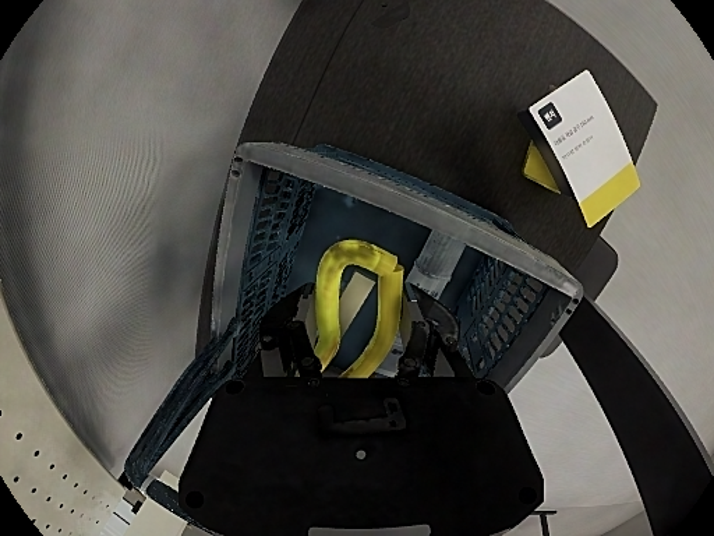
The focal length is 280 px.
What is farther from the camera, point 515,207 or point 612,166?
point 515,207

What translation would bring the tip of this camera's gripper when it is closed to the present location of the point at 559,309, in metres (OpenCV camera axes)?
(0.113, 0.002, -0.036)

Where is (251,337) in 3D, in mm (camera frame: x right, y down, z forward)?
(-99, 65, 249)

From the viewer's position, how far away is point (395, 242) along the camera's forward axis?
27.8 cm

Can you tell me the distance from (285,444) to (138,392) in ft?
1.176

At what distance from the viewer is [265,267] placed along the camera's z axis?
215 mm

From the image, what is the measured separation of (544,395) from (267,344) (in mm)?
1898

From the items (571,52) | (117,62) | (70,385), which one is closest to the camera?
(117,62)

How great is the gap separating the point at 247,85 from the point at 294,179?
0.431ft

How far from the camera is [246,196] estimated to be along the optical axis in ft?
0.468

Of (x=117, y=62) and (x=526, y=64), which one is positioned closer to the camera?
(x=117, y=62)

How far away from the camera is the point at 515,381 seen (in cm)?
14.8

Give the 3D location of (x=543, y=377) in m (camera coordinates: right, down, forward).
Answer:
(1.080, 0.635, 1.319)

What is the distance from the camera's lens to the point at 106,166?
12.5 cm

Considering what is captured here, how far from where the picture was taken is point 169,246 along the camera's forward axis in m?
0.241

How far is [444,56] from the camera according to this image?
0.205 metres

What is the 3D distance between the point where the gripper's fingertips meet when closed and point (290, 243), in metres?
0.122

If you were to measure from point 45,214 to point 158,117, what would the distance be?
10.3 cm

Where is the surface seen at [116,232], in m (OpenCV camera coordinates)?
(-0.182, -0.027, 0.160)

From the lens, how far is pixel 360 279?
0.152m

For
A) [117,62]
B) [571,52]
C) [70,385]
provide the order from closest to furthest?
[117,62] → [70,385] → [571,52]

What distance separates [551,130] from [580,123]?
29 millimetres

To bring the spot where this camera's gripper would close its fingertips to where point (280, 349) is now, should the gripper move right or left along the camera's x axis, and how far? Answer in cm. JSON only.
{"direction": "left", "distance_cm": 3.6}

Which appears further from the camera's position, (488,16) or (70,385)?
(488,16)

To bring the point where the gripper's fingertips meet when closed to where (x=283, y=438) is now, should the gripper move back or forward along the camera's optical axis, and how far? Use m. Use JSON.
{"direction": "back", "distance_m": 0.109}

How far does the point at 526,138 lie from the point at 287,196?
0.746 ft

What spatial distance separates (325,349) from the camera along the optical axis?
16.0cm
